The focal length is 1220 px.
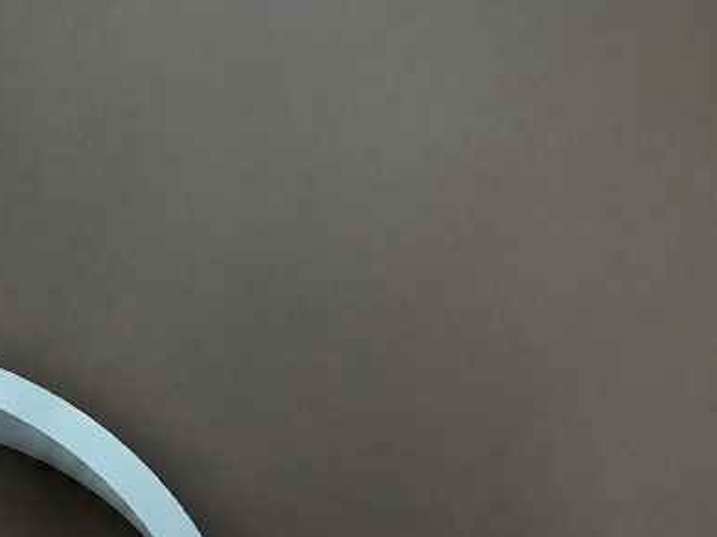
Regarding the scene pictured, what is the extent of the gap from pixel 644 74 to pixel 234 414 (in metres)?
0.119

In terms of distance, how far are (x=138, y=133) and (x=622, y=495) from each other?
126 millimetres

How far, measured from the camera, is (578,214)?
0.256 m

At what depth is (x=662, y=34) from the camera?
10.92 inches

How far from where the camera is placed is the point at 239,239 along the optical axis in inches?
9.95

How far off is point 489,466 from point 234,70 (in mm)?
105

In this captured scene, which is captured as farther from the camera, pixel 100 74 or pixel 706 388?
pixel 100 74

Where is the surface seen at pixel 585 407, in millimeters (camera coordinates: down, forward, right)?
(27, 237, 45)

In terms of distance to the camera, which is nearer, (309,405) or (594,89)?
(309,405)

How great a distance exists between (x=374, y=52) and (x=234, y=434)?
94 millimetres

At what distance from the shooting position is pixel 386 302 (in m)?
0.247

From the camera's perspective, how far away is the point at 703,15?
28.0cm

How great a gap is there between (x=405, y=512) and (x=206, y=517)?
37 mm

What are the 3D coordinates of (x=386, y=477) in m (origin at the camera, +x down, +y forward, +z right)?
(0.040, 0.231, 0.005)

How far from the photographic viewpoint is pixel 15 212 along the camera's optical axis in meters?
0.255

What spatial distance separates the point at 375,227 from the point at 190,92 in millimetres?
52

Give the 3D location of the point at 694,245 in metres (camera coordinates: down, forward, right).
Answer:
(-0.005, 0.253, 0.070)

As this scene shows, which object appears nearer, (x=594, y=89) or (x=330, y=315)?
(x=330, y=315)

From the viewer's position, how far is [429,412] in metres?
0.236

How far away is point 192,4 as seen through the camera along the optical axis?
0.916 ft

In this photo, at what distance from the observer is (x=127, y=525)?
8.90 inches
